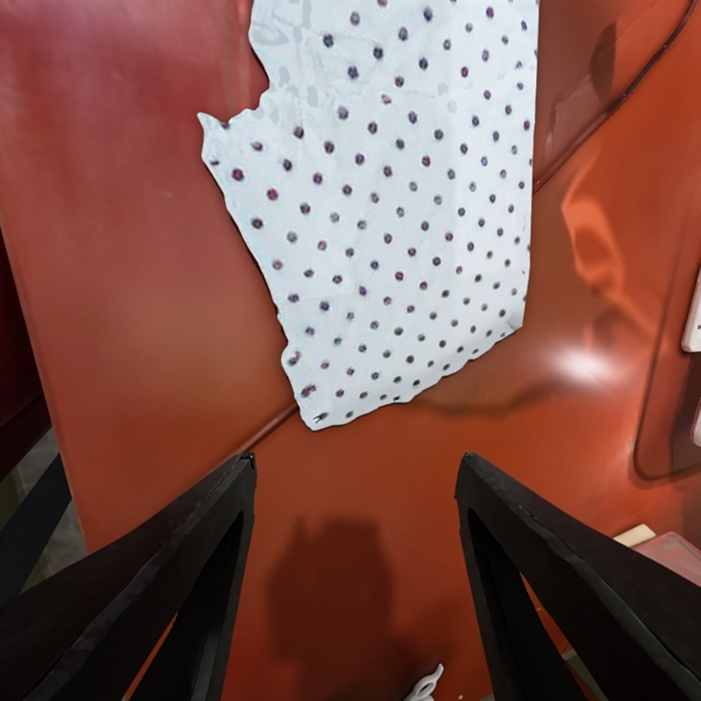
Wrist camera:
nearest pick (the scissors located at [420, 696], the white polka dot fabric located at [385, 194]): the white polka dot fabric
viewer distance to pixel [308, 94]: 21.6 centimeters
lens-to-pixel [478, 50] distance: 24.1 centimeters
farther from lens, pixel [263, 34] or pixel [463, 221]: pixel [463, 221]
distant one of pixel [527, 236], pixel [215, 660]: pixel [527, 236]
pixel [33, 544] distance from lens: 47.3 centimeters
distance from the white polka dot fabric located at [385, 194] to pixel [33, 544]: 62.5 centimeters
